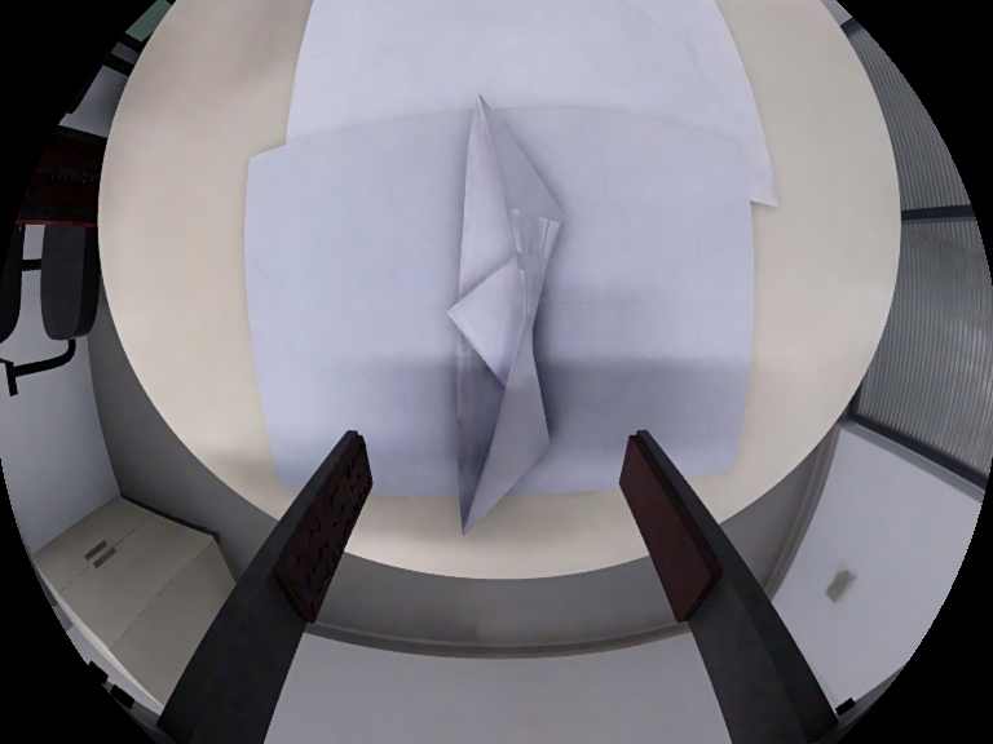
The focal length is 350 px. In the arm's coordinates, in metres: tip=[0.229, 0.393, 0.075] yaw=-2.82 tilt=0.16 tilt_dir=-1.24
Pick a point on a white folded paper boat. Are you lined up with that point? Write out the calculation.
White folded paper boat: at (499, 269)
Spot straight below the gripper: (497, 424)
Offset right in the picture ≈ 0.002 m
Offset up in the picture ≈ 0.062 m
Picture right, in the arm's axes = (cos(yaw), sin(yaw)) = (cos(-2.82), sin(-2.82)) = (-0.949, -0.316)
Picture up, in the arm's axes = (-sin(yaw), cos(yaw)) = (0.316, -0.949)
Move = offset right · picture right + offset up · picture up = 0.002 · (-0.949, -0.316) + 0.062 · (0.316, -0.949) = (0.018, -0.059) m
Goal = tip + move = (0.229, 0.393) + (0.018, -0.059) = (0.247, 0.334) m
Length of the move = √(0.018² + (-0.059)²) = 0.062 m
Lined up (within 0.02 m)? 0.062 ≥ 0.02, so no
